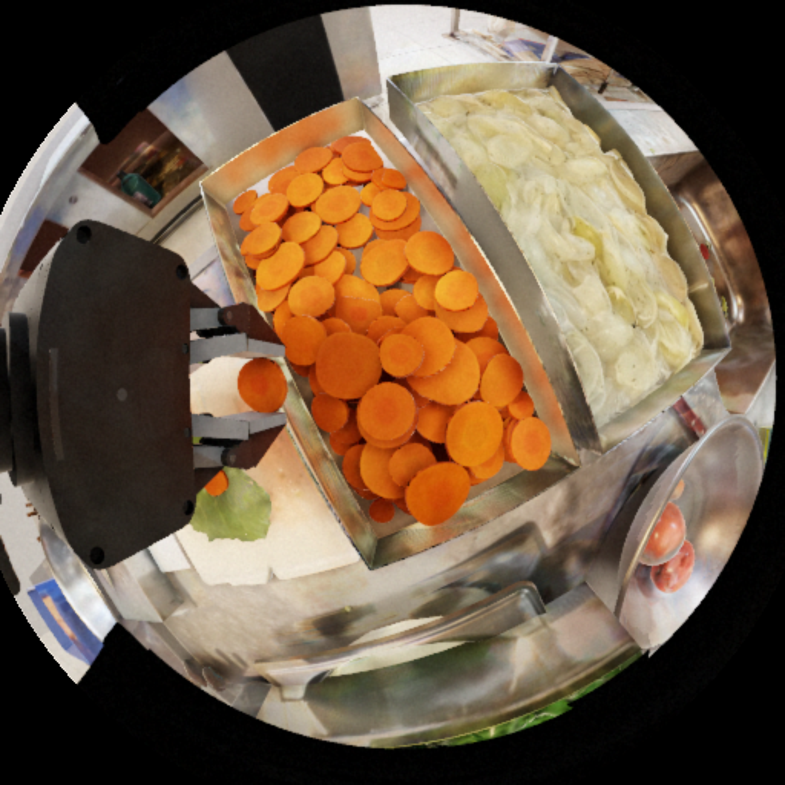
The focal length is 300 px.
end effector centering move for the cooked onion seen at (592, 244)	Right: 9.2 in and up: 4.6 in.
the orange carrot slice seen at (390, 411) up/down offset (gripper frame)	Down: 0.7 in.
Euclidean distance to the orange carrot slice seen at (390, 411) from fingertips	3.1 in.
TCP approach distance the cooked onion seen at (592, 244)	2.5 in.
